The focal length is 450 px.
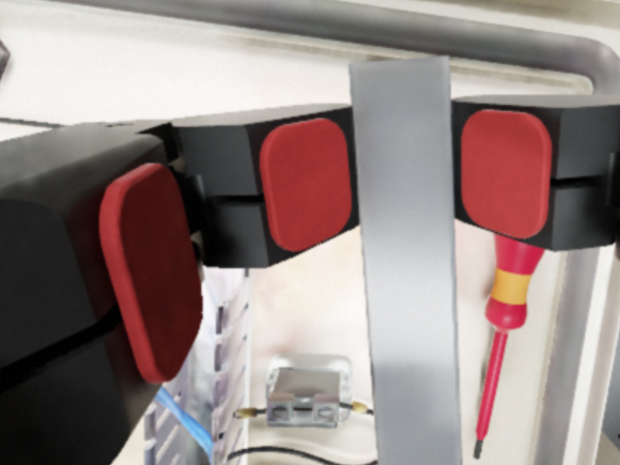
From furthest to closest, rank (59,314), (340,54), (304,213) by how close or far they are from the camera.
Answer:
(340,54) → (304,213) → (59,314)

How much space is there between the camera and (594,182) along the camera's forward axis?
0.105 meters

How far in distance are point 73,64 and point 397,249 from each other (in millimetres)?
163

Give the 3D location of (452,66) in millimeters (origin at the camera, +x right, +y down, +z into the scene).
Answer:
(66, -76, 197)

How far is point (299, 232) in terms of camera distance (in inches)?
4.99

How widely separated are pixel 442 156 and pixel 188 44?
0.130 meters

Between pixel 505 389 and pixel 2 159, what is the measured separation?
0.228 meters

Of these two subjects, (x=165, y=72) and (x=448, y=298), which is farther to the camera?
(x=165, y=72)

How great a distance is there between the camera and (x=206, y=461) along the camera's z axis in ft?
0.805

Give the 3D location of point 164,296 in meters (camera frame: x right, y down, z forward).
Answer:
(-0.023, 0.010, 0.081)

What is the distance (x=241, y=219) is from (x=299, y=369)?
0.119 meters

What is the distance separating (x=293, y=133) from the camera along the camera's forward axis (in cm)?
11.9

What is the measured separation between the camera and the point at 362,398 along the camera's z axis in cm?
23.3

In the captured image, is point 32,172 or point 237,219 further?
point 237,219

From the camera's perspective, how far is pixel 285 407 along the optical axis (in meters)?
0.196

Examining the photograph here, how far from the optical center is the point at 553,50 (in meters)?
0.180

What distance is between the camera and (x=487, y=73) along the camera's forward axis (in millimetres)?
196

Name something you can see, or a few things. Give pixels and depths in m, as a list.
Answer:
- grey duct cover (417, 258): 0.145 m
